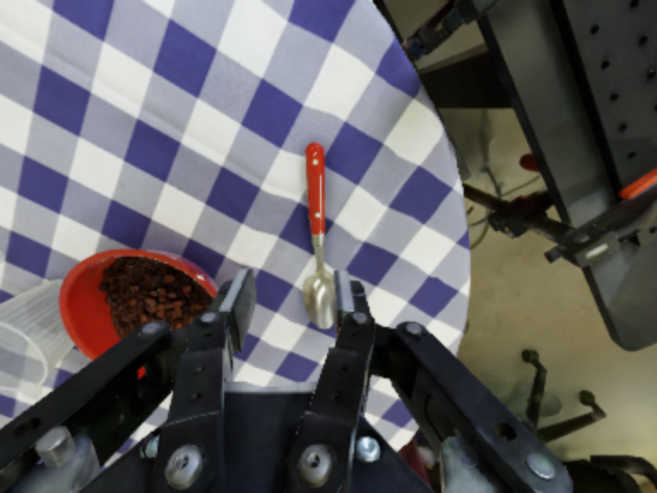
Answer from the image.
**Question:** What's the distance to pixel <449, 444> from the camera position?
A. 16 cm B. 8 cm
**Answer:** B.

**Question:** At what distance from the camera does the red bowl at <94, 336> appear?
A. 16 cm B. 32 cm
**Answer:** B.

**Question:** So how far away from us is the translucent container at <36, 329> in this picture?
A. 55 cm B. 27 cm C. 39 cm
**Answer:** B.

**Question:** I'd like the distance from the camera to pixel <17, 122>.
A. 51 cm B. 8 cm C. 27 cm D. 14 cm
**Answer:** C.

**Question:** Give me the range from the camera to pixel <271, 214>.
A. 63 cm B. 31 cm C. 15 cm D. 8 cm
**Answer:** B.

